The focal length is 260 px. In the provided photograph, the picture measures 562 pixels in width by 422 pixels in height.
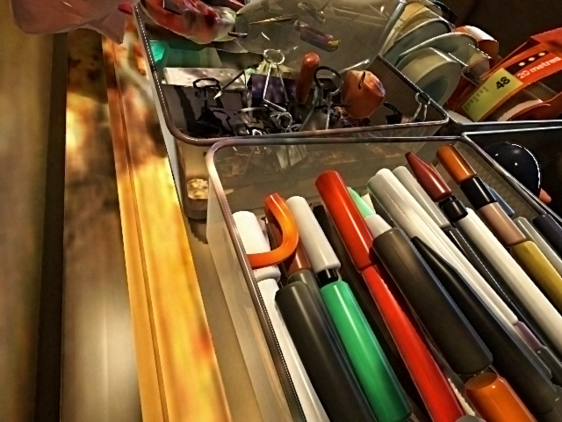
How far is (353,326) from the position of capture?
0.077 m

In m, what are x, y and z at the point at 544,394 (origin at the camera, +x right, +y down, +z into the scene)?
(0.067, 0.047, 0.068)

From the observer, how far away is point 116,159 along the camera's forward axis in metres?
0.112

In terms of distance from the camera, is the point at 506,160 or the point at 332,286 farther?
the point at 506,160

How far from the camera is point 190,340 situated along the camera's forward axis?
8.4 centimetres

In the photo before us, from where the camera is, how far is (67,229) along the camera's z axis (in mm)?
98

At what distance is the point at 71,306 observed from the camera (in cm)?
8.4

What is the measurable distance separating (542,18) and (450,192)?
1.233ft

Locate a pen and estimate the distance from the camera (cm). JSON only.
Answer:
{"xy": [420, 280], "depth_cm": 7.7}

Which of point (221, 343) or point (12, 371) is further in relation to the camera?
point (221, 343)

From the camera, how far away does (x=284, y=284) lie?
0.339ft

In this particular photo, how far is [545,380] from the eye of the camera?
0.069 m

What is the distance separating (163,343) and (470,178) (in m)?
0.148

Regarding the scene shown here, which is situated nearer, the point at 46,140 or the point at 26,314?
the point at 26,314

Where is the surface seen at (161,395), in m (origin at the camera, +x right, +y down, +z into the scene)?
(-0.032, 0.049, 0.071)

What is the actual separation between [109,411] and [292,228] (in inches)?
2.89

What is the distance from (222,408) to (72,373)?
0.044 m

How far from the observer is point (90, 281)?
0.090 meters

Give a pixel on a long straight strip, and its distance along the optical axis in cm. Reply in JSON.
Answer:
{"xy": [163, 345], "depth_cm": 8.0}
